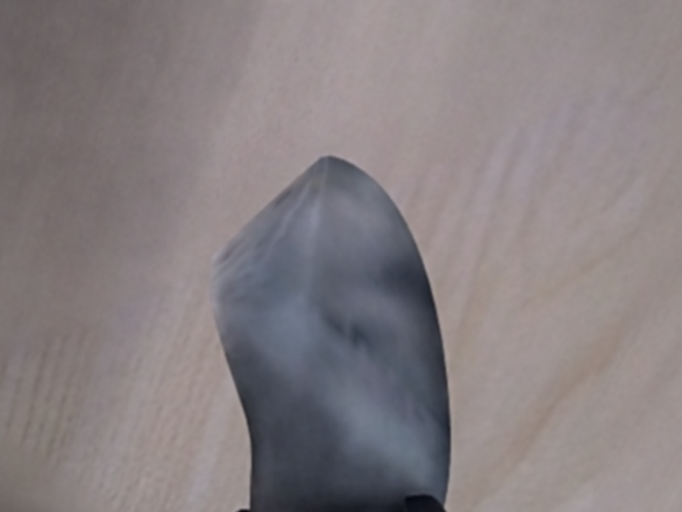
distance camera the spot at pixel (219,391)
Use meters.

Roughly 0.187 meters.

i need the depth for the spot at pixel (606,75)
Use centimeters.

Roughly 17.0 centimeters.

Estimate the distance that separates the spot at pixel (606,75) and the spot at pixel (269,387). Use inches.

Roughly 3.6 inches.

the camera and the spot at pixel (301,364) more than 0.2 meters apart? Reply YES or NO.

NO.

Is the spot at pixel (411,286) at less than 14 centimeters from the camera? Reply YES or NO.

YES.

